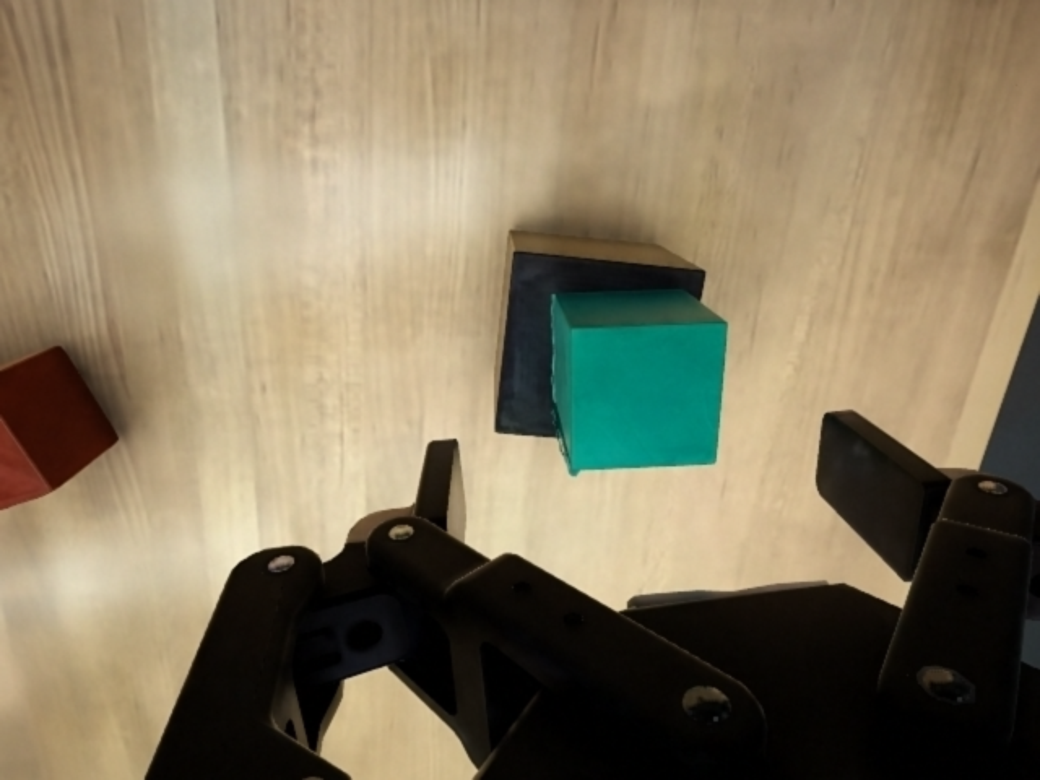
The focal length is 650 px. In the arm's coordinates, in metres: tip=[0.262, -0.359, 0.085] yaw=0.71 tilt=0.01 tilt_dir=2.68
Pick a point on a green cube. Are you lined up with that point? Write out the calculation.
Green cube: at (660, 405)
Going straight down, the gripper lands at: (615, 406)
Gap right in the picture ≈ 0.013 m
Gap up in the picture ≈ 0.000 m
Picture right, in the arm's axes = (cos(yaw), sin(yaw)) = (cos(0.71), sin(0.71)) = (0.758, 0.652)
Picture up, in the arm's axes = (-sin(yaw), cos(yaw)) = (-0.652, 0.758)
Move = gap right · picture right + gap up · picture up = 0.013 · (0.758, 0.652) + 0.000 · (-0.652, 0.758) = (0.010, 0.008) m
Target = tip + move = (0.262, -0.359) + (0.010, 0.008) = (0.272, -0.351) m
Distance to move = √(0.010² + 0.008²) = 0.013 m
Lined up (within 0.02 m)? 0.013 < 0.02, so yes
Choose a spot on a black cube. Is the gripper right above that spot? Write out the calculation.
Black cube: at (528, 291)
Going straight down, the gripper lands at: (615, 406)
Gap right in the picture ≈ -0.021 m
Gap up in the picture ≈ 0.025 m
Picture right, in the arm's axes = (cos(yaw), sin(yaw)) = (cos(0.71), sin(0.71)) = (0.758, 0.652)
Picture up, in the arm's axes = (-sin(yaw), cos(yaw)) = (-0.652, 0.758)
Move = gap right · picture right + gap up · picture up = -0.021 · (0.758, 0.652) + 0.025 · (-0.652, 0.758) = (-0.032, 0.005) m
Target = tip + move = (0.262, -0.359) + (-0.032, 0.005) = (0.230, -0.354) m
Distance to move = √((-0.032)² + 0.005²) = 0.032 m
Lined up (within 0.02 m)? 0.032 ≥ 0.02, so no
